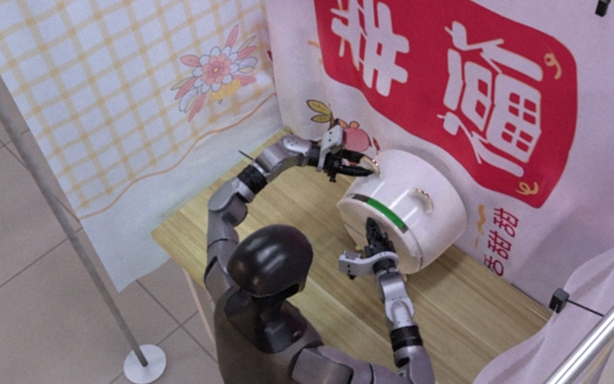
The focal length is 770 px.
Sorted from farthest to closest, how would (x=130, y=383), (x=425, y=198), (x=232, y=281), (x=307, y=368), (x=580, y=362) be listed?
(x=130, y=383)
(x=425, y=198)
(x=232, y=281)
(x=307, y=368)
(x=580, y=362)

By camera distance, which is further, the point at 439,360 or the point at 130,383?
the point at 130,383

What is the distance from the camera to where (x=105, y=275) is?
2758 mm

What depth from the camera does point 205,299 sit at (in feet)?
7.17

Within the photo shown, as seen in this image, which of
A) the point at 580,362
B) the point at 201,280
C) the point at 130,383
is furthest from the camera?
the point at 130,383

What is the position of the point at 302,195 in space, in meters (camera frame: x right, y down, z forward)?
(-0.011, 0.009, 1.964)

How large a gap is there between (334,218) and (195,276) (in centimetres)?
37.0

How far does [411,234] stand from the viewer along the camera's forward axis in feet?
5.31

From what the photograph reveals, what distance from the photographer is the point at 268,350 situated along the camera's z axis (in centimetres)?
132.1

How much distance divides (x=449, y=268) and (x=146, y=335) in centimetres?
122.5

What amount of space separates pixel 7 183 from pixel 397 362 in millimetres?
2143

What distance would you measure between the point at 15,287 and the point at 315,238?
140.1cm

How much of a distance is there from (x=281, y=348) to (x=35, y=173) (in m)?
0.76

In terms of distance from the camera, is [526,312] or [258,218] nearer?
[526,312]

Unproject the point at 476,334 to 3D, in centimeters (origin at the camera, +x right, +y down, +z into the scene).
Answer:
(37.4, 31.3, 168.9)

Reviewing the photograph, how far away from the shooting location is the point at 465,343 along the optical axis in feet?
5.50

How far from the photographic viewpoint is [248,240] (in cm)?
124.8

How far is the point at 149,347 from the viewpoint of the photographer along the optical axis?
2.55 meters

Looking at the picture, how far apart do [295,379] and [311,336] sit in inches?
3.16

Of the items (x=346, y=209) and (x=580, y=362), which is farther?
(x=346, y=209)

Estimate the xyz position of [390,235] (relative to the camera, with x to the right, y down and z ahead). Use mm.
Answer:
(178, 92, 1627)

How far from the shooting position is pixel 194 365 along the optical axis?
2512 millimetres

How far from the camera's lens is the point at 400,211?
1614 mm
